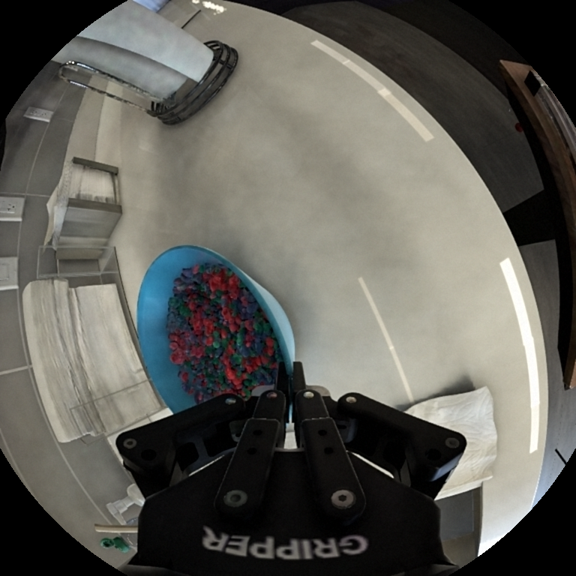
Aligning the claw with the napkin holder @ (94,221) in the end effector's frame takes 34.6 cm to the left and 15.5 cm up.
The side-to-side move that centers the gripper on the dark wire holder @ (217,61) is 9.4 cm to the left.
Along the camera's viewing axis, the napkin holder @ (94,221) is 29.0 cm out.
